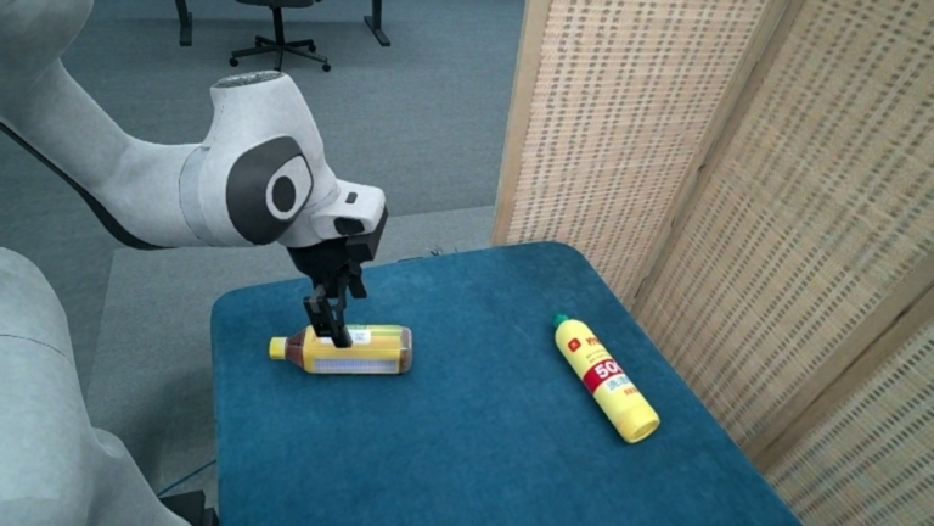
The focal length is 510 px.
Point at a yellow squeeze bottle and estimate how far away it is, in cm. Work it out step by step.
Pixel: (574, 336)
Edges: (562, 322), (647, 435)
Span in the image = √((647 - 562)² + (435 - 322)²) = 141 px
True span ≈ 20.8 cm
Distance from the camera = focal length × true span / span in the image = 510 × 20.8 / 141 = 75.2 cm
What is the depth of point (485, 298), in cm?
93.2
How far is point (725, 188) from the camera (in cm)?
109.7
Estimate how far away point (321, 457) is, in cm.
67.0
